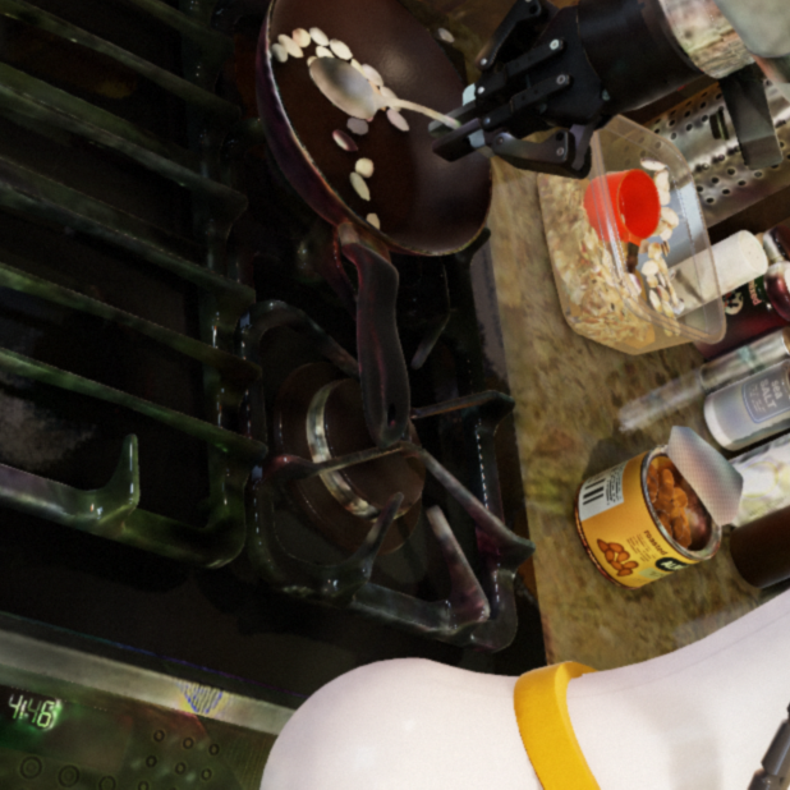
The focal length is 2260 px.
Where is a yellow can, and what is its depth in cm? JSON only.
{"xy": [614, 517], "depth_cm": 152.4}
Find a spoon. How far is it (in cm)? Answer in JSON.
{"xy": [353, 88], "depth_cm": 136.7}
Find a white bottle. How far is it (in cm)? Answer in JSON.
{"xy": [767, 486], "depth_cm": 165.7}
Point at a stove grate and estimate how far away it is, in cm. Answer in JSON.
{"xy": [473, 628], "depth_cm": 135.0}
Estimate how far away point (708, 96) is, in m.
1.74
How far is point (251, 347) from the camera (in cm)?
132.6
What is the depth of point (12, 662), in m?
1.14
